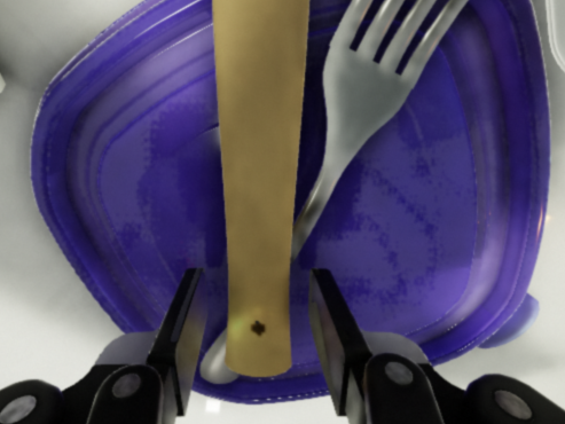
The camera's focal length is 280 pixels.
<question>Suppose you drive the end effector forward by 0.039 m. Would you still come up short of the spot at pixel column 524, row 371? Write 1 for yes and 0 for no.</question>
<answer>0</answer>
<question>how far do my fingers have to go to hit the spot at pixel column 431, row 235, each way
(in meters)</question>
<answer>right by 0.062, up by 0.017, forward by 0.011</answer>
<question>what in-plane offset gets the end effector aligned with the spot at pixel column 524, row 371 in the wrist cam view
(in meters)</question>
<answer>right by 0.135, down by 0.065</answer>
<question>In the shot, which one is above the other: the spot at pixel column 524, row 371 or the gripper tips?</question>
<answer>the gripper tips</answer>
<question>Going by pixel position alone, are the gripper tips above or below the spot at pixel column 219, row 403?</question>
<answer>above</answer>
